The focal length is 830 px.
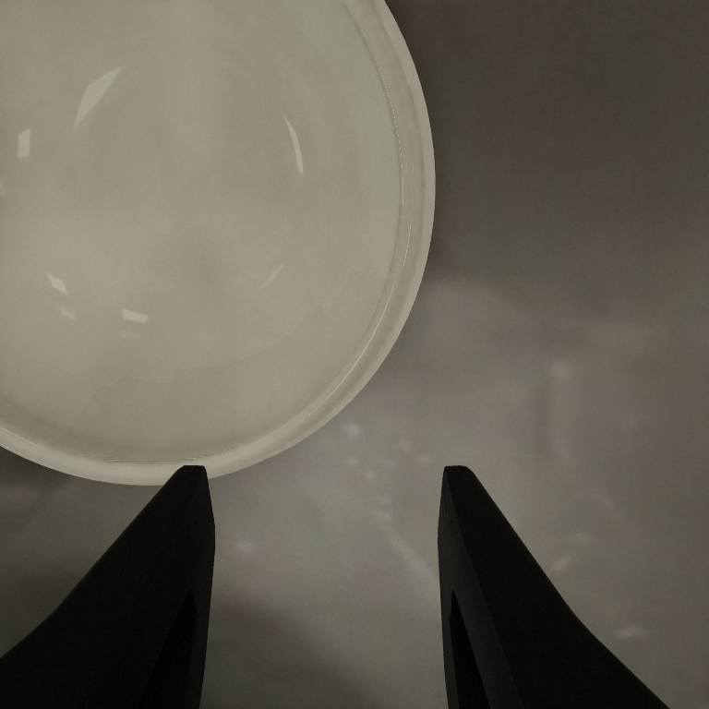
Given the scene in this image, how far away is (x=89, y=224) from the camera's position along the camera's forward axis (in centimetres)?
20.3

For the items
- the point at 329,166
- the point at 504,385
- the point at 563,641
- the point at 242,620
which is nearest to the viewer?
the point at 563,641

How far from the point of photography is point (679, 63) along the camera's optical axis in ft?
0.595

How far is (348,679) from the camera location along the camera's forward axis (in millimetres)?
238

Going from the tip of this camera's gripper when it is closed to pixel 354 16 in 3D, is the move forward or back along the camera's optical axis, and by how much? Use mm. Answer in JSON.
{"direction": "forward", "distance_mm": 33}

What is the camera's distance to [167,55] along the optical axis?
0.622ft

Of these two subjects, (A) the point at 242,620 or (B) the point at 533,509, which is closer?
(B) the point at 533,509

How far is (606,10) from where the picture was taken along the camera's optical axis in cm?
18.1

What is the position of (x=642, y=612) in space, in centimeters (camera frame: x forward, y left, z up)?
(21.9, -7.6, -6.8)

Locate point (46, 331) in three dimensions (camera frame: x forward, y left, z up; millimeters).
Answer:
(197, 73, 5)

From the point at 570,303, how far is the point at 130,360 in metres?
0.107

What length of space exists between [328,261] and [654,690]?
14.7cm

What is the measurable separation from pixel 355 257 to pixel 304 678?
131 millimetres

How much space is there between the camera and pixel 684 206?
190 millimetres

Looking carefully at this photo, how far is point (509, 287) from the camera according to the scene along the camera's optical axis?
20.0 cm

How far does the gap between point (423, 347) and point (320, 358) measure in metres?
0.037

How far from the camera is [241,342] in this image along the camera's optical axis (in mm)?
197

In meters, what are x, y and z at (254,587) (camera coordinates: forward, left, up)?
(0.234, 0.028, -0.066)

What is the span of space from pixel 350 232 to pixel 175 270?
0.158ft

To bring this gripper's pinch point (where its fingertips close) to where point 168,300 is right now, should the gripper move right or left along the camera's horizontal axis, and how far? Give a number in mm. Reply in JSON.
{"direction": "left", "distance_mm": 42}

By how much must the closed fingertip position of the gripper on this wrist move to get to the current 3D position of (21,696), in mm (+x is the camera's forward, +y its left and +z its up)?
(-45, 21, -7)

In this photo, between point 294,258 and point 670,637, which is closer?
point 294,258

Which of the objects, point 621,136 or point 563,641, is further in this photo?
point 621,136

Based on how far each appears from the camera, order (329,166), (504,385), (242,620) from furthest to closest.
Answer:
(242,620), (504,385), (329,166)

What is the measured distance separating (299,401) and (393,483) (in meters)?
0.054

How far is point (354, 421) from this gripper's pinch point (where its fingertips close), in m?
0.109

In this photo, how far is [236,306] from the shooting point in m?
0.201
